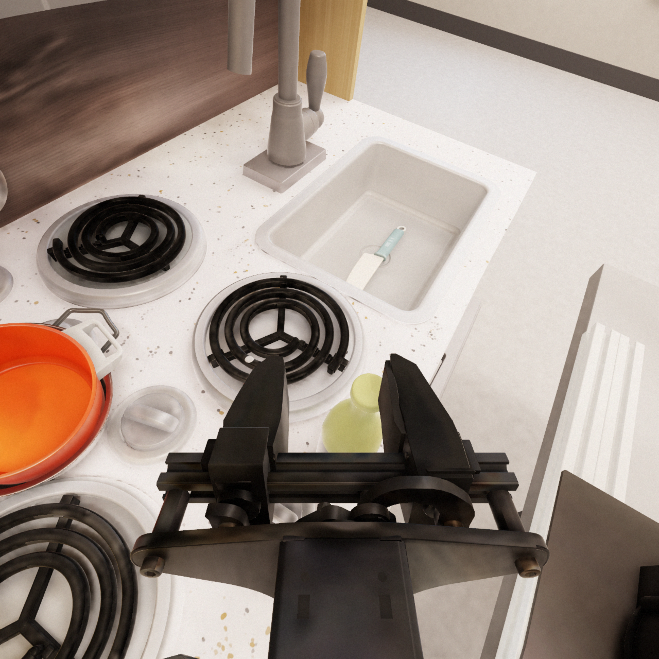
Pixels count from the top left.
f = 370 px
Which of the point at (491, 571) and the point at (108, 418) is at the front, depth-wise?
The point at (491, 571).
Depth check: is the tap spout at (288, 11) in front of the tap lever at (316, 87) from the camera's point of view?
Yes.
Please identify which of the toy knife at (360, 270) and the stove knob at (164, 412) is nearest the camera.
The stove knob.
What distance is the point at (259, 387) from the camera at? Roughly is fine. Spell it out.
Twelve centimetres.
